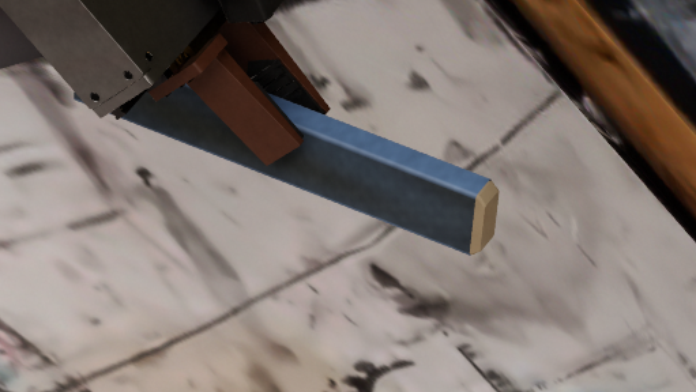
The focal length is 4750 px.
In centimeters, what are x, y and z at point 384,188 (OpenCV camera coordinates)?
(1.8, -0.4, 227.2)

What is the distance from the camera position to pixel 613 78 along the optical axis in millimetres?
2609

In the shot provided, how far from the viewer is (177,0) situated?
2.25 meters

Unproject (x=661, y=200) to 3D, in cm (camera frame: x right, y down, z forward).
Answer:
(16.7, 0.3, 253.9)

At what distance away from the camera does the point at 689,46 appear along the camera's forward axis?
8.744 feet

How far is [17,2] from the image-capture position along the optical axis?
222.5 cm

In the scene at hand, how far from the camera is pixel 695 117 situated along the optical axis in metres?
2.62

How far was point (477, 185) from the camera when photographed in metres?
2.25

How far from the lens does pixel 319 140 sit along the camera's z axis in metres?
2.27

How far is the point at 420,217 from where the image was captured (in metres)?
2.27

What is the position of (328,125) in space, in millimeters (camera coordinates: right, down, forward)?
(-9, -34, 2279)

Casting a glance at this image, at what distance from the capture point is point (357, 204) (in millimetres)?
2286
